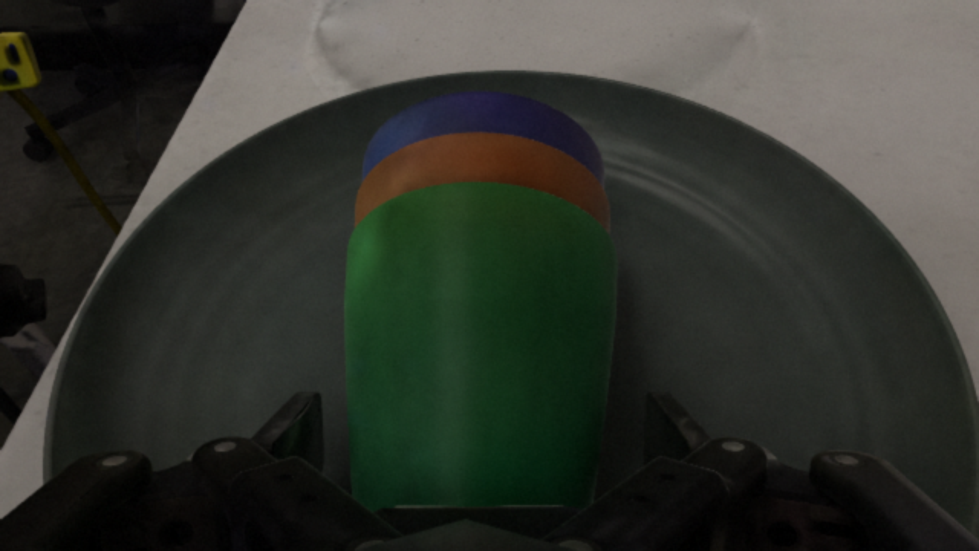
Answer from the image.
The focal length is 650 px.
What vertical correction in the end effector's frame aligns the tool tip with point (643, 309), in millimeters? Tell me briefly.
The gripper should go 21 mm up.
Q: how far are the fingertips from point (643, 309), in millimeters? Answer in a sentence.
From the end effector fingertips to point (643, 309) it is 72 mm.
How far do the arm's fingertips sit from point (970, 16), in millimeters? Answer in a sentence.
The Euclidean distance from the gripper fingertips to point (970, 16) is 387 mm.
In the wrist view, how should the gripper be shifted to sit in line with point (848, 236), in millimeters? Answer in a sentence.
Pointing the fingers straight at point (848, 236) calls for a shift of 122 mm right and 47 mm up.
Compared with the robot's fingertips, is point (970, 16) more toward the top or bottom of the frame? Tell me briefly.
Point (970, 16) is closer to the top edge than the robot's fingertips.
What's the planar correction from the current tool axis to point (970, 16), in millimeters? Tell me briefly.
The gripper should go 280 mm right and 161 mm up.
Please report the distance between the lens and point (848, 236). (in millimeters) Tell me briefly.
The camera is separated from point (848, 236) by 216 mm.
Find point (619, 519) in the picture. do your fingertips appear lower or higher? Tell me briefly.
In the picture, the fingertips appear higher than point (619, 519).
